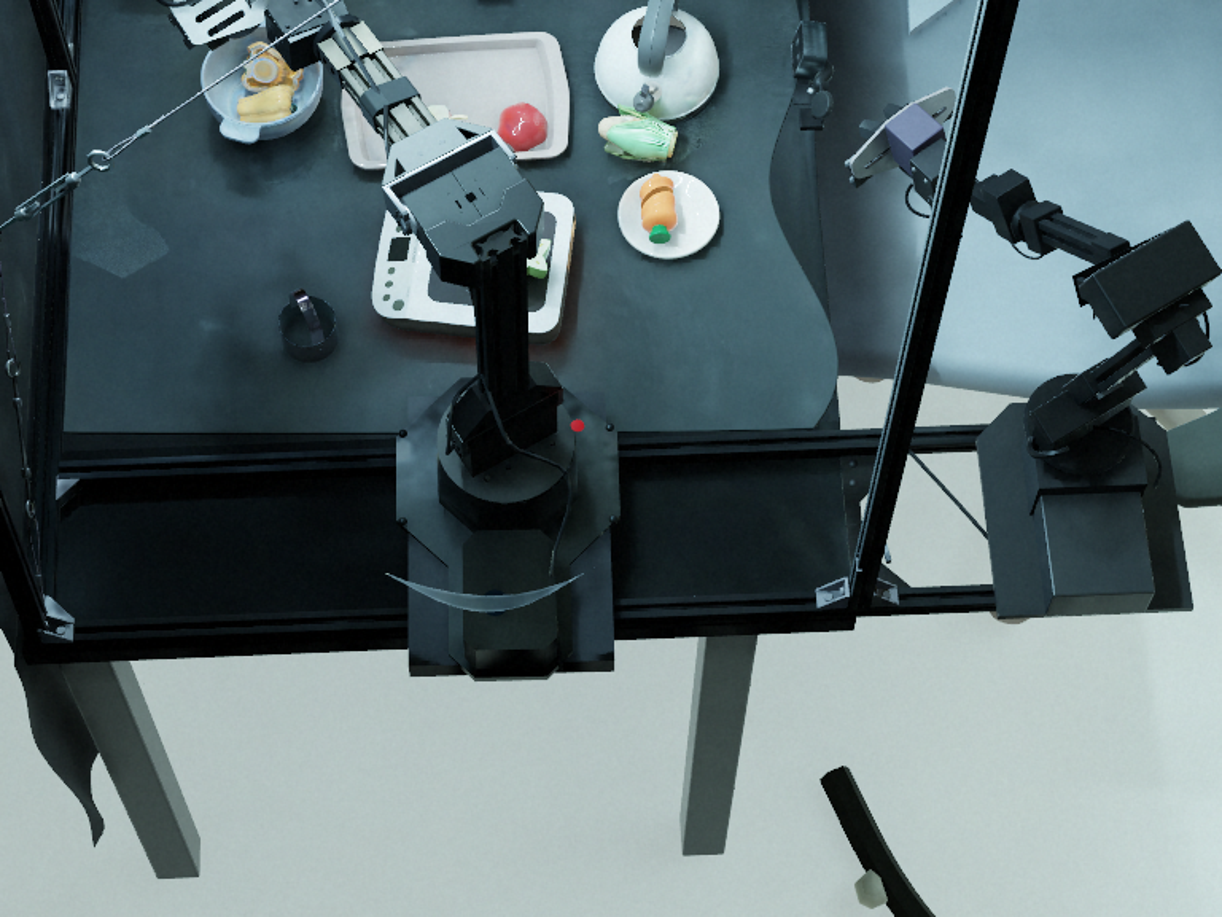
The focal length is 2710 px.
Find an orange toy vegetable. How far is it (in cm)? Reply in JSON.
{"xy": [665, 217], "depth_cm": 261.9}
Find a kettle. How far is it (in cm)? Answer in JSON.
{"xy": [657, 74], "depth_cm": 264.8}
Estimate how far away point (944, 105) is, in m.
2.470
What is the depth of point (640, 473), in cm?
253.8
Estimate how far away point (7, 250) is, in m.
2.443
